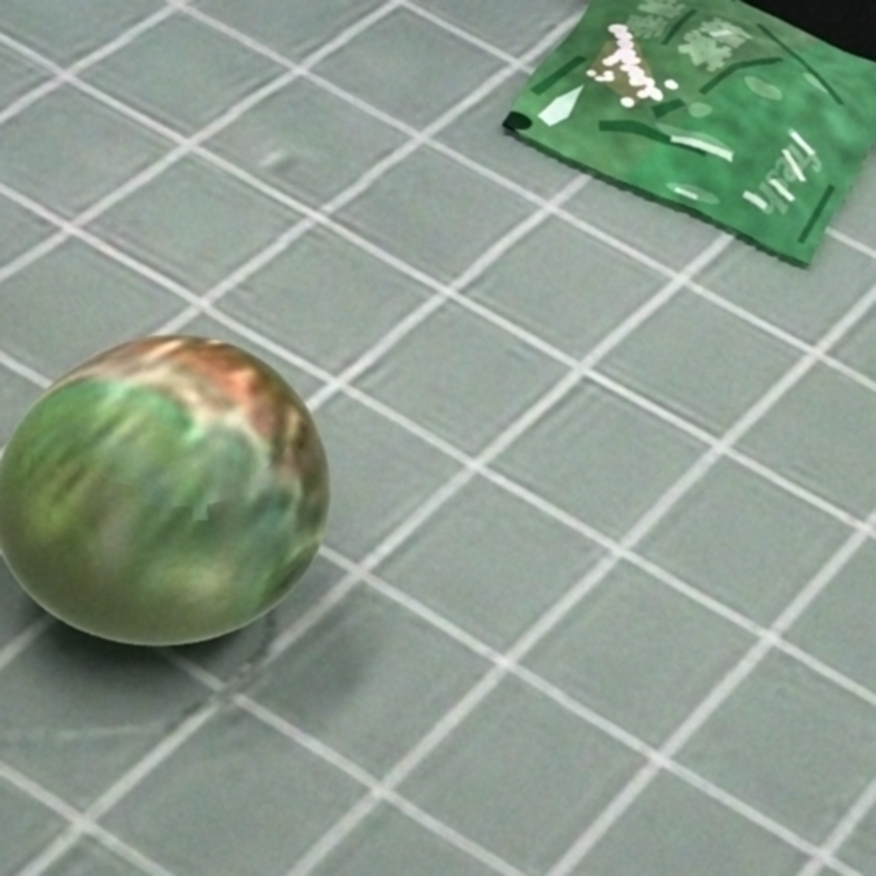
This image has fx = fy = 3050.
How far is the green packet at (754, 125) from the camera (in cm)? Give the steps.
Physical span ≈ 8.8 cm
Edge pixels: (564, 39), (857, 173)
Span in pixels = sqrt((857 - 564)^2 + (173 - 39)^2) = 322 px
Distance = focal length * physical span / span in pixels = 3050 * 8.8 / 322 = 83.4 cm
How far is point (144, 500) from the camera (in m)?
0.59
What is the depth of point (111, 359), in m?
0.61
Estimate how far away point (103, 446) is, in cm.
59.3
